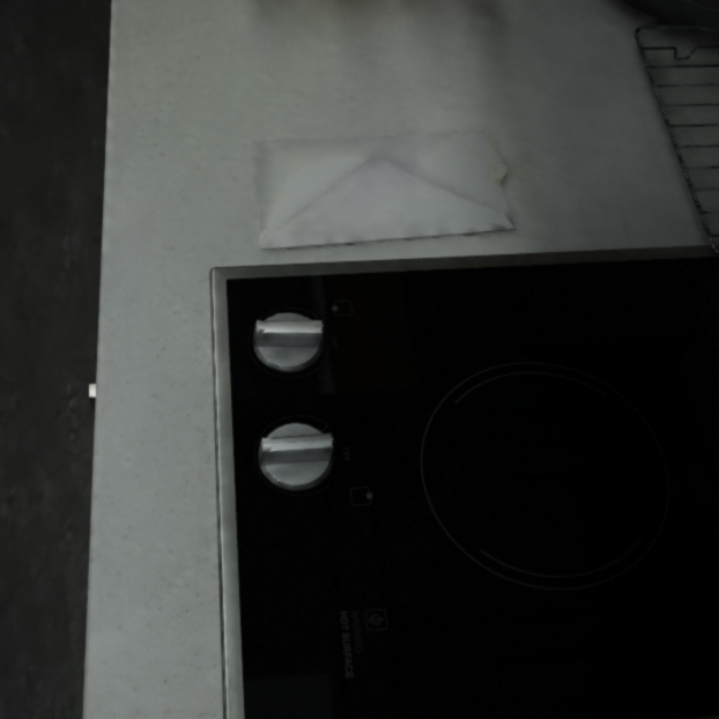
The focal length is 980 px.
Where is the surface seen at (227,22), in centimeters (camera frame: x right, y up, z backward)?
(-10.0, 25.4, -74.0)

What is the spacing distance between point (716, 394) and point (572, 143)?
215 millimetres

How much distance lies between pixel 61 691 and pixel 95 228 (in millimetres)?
792

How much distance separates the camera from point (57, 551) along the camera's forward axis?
1416mm

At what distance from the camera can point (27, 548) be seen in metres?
1.416

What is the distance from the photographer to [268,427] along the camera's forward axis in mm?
556

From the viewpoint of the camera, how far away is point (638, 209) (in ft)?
2.196

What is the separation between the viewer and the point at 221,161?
66.7cm

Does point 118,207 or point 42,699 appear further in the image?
point 42,699

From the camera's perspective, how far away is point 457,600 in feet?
1.677

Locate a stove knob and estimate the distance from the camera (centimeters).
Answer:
(276,340), 57.2 centimeters

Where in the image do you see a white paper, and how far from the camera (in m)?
(361, 207), 0.644 m

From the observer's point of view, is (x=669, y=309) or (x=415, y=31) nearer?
(x=669, y=309)

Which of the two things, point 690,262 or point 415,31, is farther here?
point 415,31

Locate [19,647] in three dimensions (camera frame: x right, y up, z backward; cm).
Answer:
(-46.4, -39.3, -134.2)

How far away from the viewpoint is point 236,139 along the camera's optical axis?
679 millimetres

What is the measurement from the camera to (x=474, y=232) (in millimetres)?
647

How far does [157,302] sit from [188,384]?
62mm

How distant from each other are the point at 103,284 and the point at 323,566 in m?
0.228
